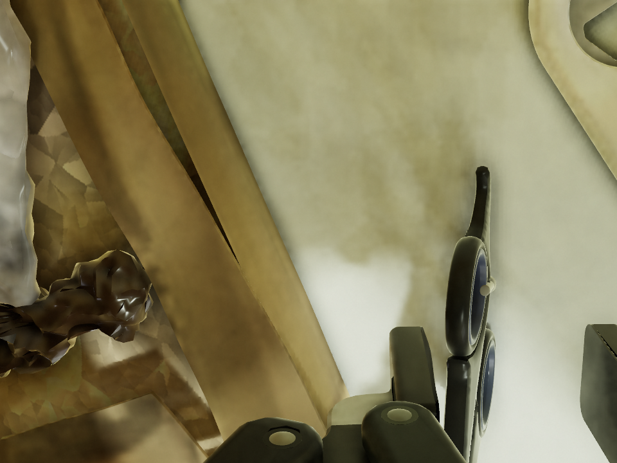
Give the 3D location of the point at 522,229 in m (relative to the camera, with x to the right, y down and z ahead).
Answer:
(0.058, 0.000, 0.207)

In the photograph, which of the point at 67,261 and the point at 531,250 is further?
the point at 67,261

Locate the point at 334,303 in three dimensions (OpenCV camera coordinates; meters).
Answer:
(0.008, 0.022, 0.234)

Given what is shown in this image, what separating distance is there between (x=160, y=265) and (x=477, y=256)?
8.5 centimetres

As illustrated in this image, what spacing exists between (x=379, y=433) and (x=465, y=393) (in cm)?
7.3

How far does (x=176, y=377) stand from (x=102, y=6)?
111mm

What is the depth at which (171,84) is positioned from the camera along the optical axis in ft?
0.675

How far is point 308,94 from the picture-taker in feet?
0.719

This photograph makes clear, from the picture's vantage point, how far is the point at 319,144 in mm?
222

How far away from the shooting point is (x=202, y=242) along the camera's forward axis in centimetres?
20.5

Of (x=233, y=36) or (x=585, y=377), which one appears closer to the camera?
(x=585, y=377)

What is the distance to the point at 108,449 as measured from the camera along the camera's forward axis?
23.2 centimetres

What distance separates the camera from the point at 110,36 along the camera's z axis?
20.0 cm

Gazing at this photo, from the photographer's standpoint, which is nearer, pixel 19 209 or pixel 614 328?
pixel 614 328

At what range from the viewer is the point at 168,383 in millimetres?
244

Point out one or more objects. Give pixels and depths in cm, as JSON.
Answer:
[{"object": "black scissors", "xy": [468, 307], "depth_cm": 17.7}]

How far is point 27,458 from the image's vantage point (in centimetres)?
24.8

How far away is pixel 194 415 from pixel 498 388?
9.4cm
